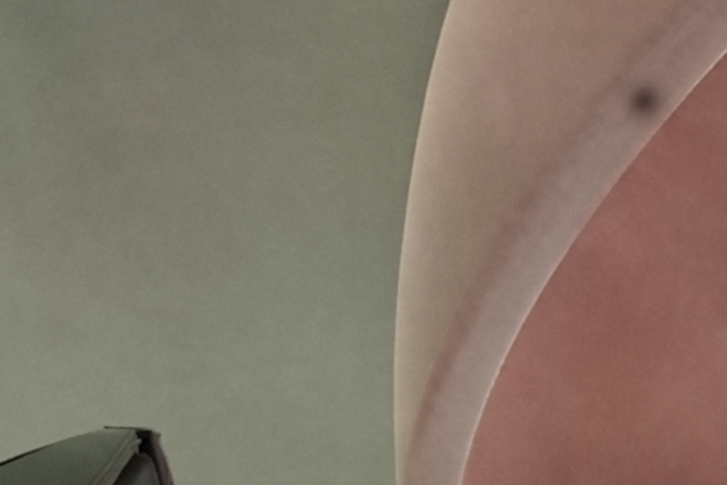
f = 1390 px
[request] I'm aiming for the spot at x=673, y=159: left or right from here?
[reply] right
[request] Tell me whether the jaws would still fall short of the spot at x=673, y=159 once pushed 2.8 cm along their axis. Return a boolean.
[reply] True
